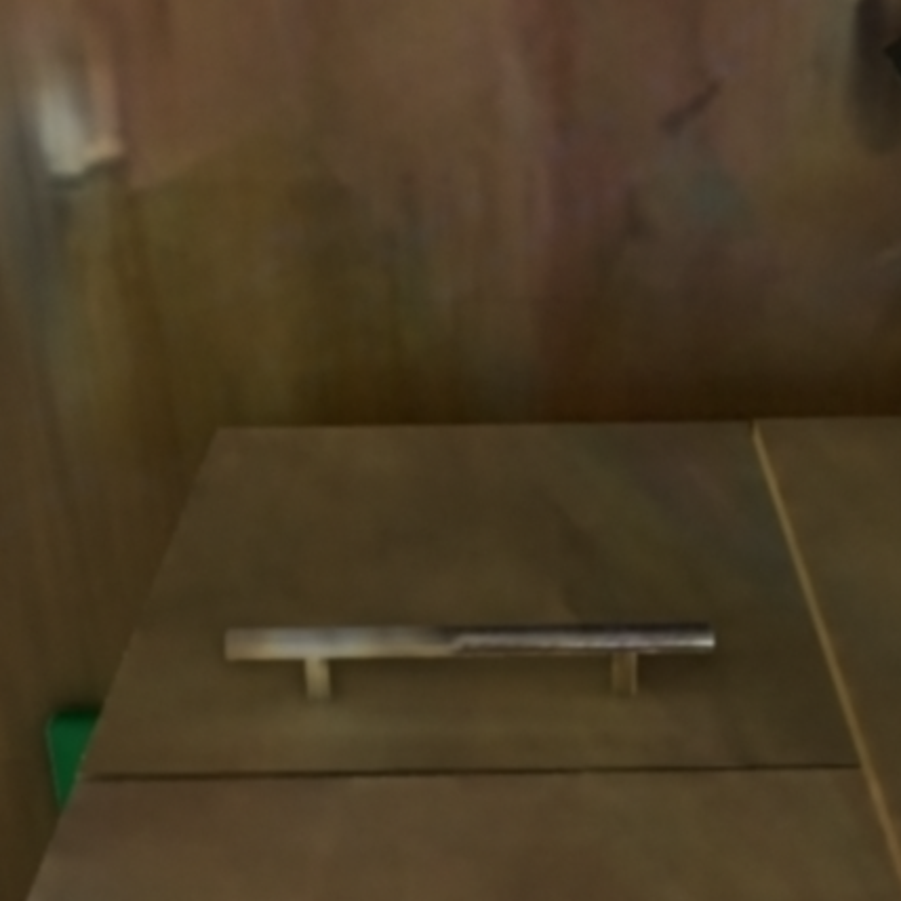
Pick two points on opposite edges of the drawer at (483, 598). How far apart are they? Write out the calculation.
Actual size ≈ 29.9 cm
Opposite edges: (145, 605), (804, 593)
Size in the image = √((804 - 145)² + (605 - 593)²) = 659 px
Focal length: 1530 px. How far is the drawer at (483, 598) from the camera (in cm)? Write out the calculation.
Distance from the camera = focal length × actual size / size in the image = 1530 × 29.9 / 659 = 69.4 cm
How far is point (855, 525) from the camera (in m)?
0.75
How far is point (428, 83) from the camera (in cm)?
87.3
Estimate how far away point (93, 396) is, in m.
0.95
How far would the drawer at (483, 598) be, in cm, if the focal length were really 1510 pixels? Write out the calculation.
Distance from the camera = focal length × actual size / size in the image = 1510 × 29.9 / 659 = 68.5 cm
